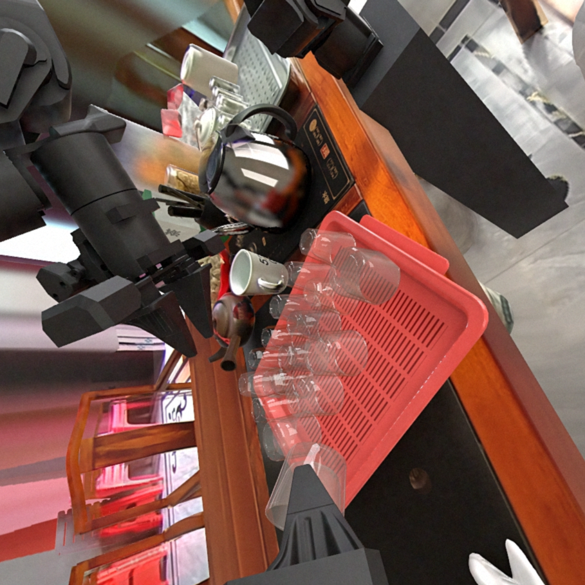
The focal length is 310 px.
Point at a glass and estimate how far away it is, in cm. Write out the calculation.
Location: (346, 349)
Edge pixels: (303, 352), (368, 352)
Apparent size = 368 − 303 = 65 px
True size ≈ 7.2 cm
Distance from the camera = focal length × true size ÷ apparent size = 310 × 7.2 ÷ 65 = 34.3 cm
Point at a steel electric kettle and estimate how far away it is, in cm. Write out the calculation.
Location: (278, 180)
Edge pixels: (218, 170), (311, 166)
Apparent size = √((311 − 218)² + (170 − 166)²) = 93 px
True size ≈ 14.8 cm
Distance from the camera = focal length × true size ÷ apparent size = 310 × 14.8 ÷ 93 = 49.3 cm
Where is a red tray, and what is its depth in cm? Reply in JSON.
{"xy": [417, 336], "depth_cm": 29.9}
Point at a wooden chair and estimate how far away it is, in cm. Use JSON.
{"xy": [108, 450], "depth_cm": 132.0}
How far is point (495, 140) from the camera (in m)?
0.559
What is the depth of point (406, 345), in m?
0.308
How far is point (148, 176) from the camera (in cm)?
70.5
